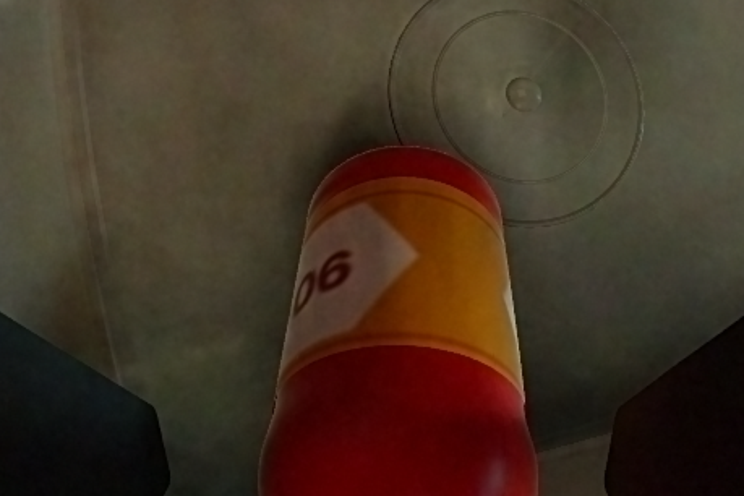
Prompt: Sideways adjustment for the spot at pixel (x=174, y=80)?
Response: About 4.5 centimeters left.

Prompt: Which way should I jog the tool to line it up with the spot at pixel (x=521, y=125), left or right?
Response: Right, as far as I can tell.

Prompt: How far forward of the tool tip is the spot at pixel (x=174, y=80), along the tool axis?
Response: Still 5.9 centimeters.

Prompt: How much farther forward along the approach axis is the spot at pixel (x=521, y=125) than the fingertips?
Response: The spot at pixel (x=521, y=125) is 6.5 centimeters ahead.

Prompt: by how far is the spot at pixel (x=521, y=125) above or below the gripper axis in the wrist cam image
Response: Should be 3.5 centimeters up.

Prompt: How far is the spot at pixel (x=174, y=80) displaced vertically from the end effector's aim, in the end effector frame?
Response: It's 4.6 centimeters up.

